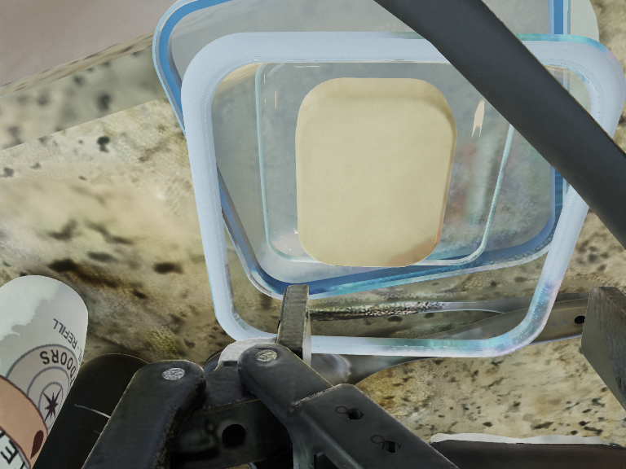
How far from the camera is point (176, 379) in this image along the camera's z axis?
4.21 inches

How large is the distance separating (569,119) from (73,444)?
1.079ft

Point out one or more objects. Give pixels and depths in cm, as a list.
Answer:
- bread [343,172]: 23.7 cm

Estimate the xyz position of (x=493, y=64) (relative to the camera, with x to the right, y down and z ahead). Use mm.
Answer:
(14, -13, 42)

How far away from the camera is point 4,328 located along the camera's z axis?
0.921 ft

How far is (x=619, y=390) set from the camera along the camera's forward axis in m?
0.137

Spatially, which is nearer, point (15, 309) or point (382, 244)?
point (382, 244)

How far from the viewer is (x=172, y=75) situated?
0.788 feet

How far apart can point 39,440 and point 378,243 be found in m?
0.194

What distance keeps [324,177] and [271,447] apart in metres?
0.143

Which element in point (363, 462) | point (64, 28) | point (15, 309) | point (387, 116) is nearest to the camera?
point (363, 462)

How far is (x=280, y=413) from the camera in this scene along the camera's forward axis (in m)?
0.098

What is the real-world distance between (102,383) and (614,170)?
0.347 metres

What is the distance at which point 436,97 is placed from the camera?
0.222 metres

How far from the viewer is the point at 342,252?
10.36 inches

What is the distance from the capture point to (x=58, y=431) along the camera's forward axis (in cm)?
31.1

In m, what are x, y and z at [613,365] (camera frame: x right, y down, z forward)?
(0.077, 0.034, 0.140)

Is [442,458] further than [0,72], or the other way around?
[0,72]
